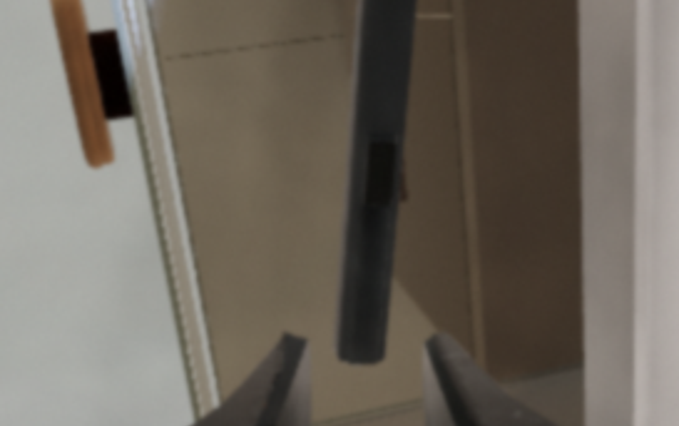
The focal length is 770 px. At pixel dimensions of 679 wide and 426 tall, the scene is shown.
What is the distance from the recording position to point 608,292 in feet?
0.48

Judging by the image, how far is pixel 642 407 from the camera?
5.67 inches

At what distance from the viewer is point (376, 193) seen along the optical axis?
0.19 m

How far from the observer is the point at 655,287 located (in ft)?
0.51

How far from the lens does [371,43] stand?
0.18 m

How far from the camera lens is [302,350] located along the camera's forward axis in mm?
133

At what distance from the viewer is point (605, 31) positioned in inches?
5.27

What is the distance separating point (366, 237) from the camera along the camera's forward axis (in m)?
0.19
